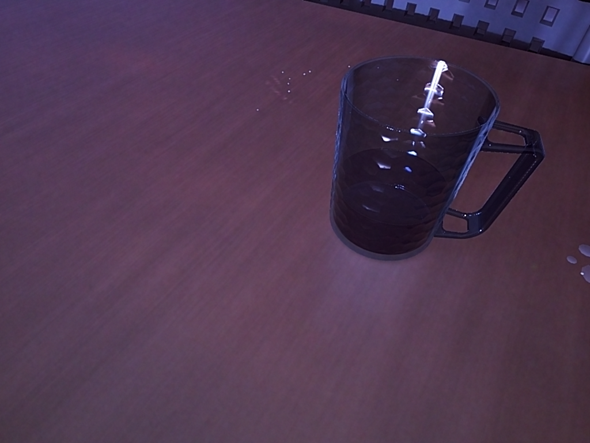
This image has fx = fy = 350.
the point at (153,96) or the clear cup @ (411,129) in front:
the clear cup @ (411,129)
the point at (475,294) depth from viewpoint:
211 mm
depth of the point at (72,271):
219 mm
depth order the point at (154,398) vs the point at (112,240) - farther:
the point at (112,240)
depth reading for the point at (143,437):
161 mm
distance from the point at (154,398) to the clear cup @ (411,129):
212 mm
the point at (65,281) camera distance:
214 mm
